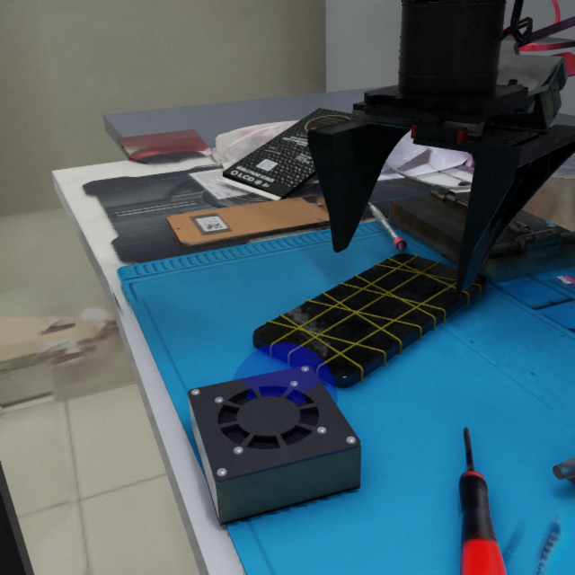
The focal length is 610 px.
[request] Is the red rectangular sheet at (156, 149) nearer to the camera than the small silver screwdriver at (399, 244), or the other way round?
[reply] The small silver screwdriver
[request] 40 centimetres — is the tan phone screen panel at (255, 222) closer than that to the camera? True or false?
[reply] False
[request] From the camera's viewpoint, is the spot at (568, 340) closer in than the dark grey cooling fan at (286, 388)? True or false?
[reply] False
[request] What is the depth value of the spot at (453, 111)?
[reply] 33.2 centimetres
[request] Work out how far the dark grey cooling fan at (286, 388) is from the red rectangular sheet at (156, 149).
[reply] 62.9 centimetres
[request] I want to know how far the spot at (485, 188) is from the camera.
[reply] 31.8 centimetres
